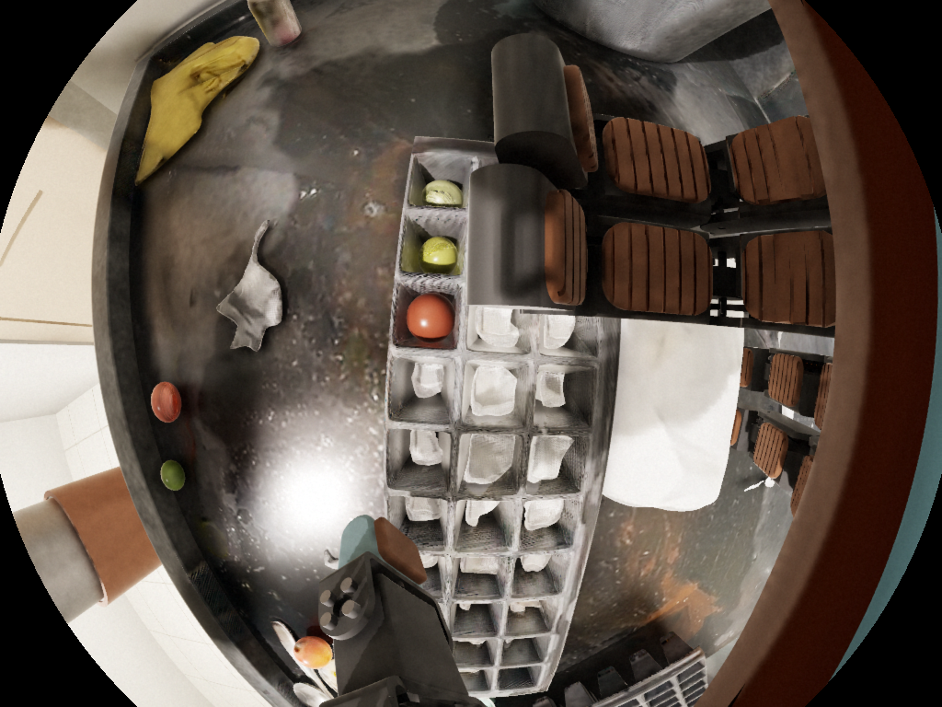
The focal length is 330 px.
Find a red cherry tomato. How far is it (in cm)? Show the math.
Pixel: (438, 320)
Opposite edges: (430, 292), (430, 343)
Apparent span = 343 - 292 = 51 px
Physical span ≈ 2.0 cm
Depth = focal length · physical span / apparent span = 330 · 2.0 / 51 = 12.9 cm
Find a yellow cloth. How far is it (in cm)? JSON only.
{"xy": [229, 60], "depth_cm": 13.5}
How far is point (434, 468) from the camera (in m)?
0.14
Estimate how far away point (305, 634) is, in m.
0.15
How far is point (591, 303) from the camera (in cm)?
6.4
